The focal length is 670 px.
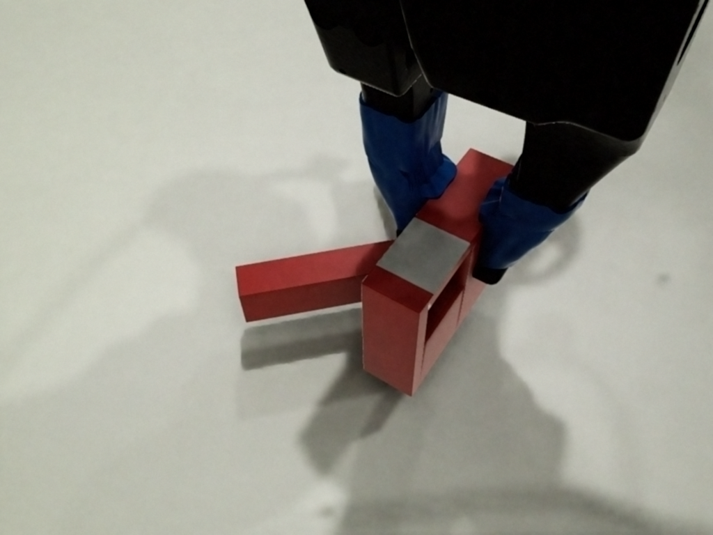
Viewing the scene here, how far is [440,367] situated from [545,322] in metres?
0.038

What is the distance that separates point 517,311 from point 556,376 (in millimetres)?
25

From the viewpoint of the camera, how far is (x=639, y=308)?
0.709ft

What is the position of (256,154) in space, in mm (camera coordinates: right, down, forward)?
(-40, -44, 265)

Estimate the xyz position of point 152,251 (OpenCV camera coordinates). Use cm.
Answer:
(-7.2, -0.6, 23.6)

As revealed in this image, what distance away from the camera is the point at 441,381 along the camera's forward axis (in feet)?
0.663

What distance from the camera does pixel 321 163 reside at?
0.261 meters

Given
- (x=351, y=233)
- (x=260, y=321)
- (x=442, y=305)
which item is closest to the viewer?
(x=442, y=305)

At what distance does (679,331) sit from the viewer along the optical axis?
0.211 metres

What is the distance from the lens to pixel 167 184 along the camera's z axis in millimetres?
256

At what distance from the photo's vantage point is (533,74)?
10.9 cm

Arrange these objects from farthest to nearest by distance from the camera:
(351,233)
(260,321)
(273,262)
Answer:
(351,233), (260,321), (273,262)

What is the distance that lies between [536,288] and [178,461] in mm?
124

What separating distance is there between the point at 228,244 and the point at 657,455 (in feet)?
0.496

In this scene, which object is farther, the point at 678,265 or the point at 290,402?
the point at 678,265

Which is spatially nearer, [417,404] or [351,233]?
[417,404]

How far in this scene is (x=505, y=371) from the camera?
0.204 meters

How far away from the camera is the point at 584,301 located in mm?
218

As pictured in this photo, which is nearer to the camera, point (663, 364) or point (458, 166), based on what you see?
point (458, 166)

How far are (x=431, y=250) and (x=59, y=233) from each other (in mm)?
149

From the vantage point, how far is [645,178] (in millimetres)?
251

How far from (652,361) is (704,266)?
4.5cm

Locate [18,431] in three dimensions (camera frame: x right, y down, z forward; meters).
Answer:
(-0.099, 0.048, 0.196)
